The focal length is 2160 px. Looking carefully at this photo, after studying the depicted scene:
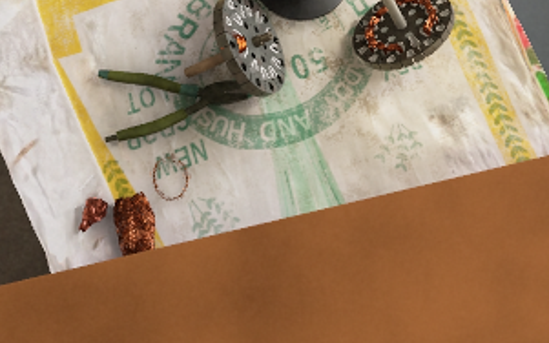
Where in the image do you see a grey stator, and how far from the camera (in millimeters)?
(252, 62), 2442 millimeters

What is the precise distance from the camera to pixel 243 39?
7.979ft

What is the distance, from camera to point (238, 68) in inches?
95.39

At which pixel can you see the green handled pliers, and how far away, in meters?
[208, 97], 2.502 meters

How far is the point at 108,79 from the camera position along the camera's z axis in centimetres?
251.0

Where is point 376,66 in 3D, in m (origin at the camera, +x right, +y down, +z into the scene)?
(0.117, -0.120, 2.477)

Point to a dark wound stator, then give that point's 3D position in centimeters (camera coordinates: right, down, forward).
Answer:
(382, 37), at (12.5, -15.5, 250.1)

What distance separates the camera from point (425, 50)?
245.3cm

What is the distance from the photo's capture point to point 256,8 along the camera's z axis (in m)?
2.508

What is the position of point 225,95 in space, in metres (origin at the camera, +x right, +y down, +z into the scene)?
(-0.057, -0.088, 2.503)

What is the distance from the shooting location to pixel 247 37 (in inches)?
96.92

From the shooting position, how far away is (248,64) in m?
2.442

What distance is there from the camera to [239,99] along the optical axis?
8.217 ft
